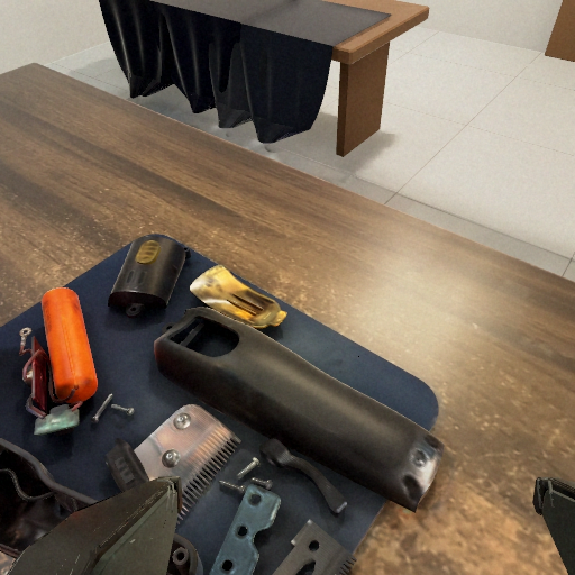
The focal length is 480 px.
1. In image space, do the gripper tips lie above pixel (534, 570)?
yes
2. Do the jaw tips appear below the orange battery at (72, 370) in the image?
yes
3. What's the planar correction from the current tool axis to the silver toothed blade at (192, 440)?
left 5.4 cm, then down 7.1 cm
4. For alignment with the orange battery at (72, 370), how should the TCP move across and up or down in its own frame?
left 11.3 cm, then down 4.3 cm
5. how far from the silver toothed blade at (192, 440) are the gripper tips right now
15.6 cm
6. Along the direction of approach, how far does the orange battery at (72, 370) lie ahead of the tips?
14.3 cm
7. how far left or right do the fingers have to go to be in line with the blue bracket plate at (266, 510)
left 2.0 cm
